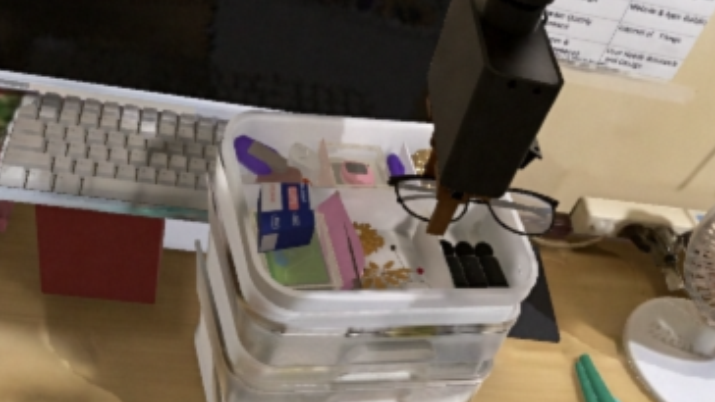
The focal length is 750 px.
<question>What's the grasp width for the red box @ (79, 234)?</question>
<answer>117 mm</answer>
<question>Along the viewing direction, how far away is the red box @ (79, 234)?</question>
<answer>724 mm</answer>
